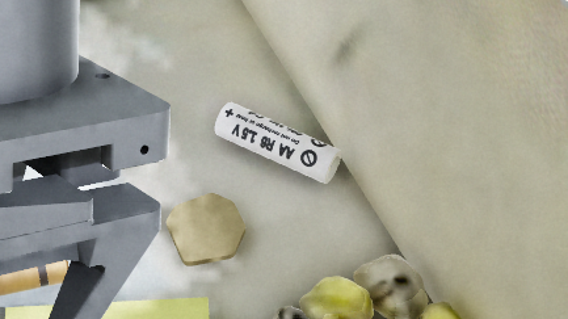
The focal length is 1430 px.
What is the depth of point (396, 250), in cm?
53.1
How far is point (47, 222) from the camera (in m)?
0.35
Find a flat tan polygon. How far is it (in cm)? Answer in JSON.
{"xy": [215, 231], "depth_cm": 53.1}
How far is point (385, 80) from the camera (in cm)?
49.9
